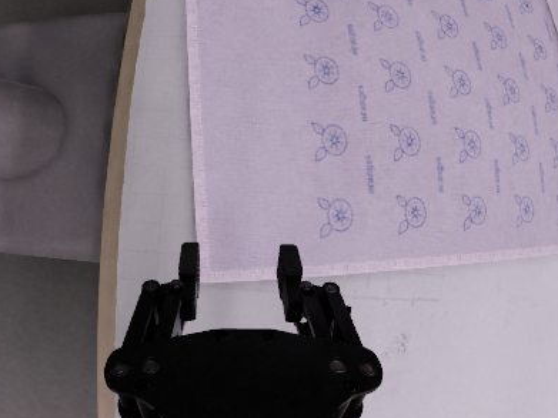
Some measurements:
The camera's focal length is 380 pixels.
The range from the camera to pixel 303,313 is 15.3 cm.
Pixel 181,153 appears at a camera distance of 24.9 cm.
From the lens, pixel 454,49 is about 28.4 cm away.
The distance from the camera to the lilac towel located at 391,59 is 27.3 cm.
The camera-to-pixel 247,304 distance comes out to 25.1 cm.
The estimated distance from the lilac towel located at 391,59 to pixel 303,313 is 21.3 cm.
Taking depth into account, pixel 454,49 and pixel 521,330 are 24.7 cm apart.
